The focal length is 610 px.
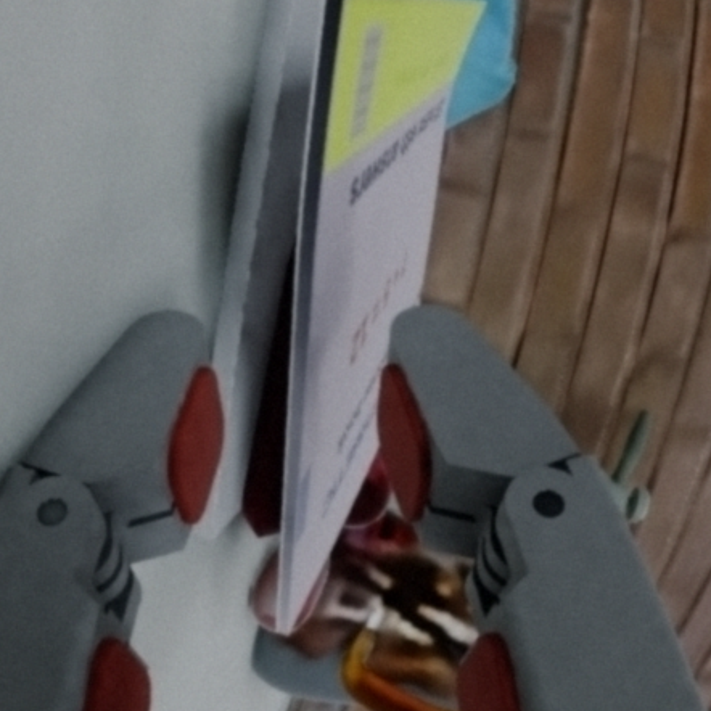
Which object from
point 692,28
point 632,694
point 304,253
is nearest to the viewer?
point 632,694

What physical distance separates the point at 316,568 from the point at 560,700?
0.19 m

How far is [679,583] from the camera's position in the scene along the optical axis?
0.61m

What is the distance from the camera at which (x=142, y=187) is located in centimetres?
12.3

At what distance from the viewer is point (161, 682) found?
223 millimetres

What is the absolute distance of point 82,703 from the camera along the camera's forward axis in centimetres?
7.6

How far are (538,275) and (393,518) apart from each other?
28.6 centimetres

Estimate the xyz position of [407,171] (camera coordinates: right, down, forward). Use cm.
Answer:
(2.1, -7.0, 22.6)

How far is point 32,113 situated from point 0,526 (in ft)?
0.24

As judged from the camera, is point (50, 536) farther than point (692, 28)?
No

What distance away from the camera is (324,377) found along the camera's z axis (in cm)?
17.8

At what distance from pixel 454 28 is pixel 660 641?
0.22 m

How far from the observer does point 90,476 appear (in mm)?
104

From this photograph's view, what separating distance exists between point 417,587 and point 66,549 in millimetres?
317

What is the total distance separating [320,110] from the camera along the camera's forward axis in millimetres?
121

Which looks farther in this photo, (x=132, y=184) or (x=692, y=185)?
(x=692, y=185)

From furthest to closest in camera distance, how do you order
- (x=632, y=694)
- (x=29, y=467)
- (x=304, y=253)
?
(x=304, y=253) → (x=29, y=467) → (x=632, y=694)

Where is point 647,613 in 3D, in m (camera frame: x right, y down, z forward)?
(0.048, 0.043, 0.087)

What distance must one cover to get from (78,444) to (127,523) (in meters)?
0.02

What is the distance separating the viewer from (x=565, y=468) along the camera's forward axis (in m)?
0.11

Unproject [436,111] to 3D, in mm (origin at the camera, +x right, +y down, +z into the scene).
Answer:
(38, -109, 259)

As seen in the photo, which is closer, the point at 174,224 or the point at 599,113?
the point at 174,224

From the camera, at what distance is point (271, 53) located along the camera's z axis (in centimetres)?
15.5
